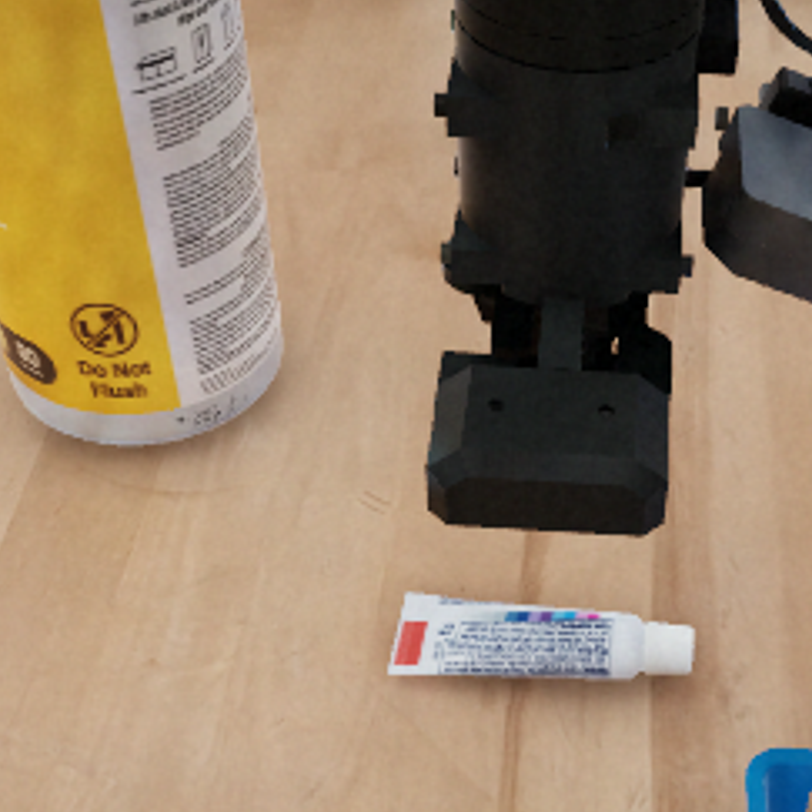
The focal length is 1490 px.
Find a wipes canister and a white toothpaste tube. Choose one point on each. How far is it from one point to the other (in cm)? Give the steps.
Wipes canister: at (175, 332), depth ~ 53.5 cm
White toothpaste tube: at (452, 626), depth ~ 50.2 cm
Difference across the image ~ 14.6 cm
Depth difference = 53.5 - 50.2 = 3.3 cm
Straight-line distance = sqrt(difference across the image**2 + depth difference**2) = sqrt(14.6**2 + 3.3**2) = 15.0 cm
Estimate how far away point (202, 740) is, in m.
0.479
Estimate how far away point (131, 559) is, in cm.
53.2
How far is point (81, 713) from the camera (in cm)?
48.6
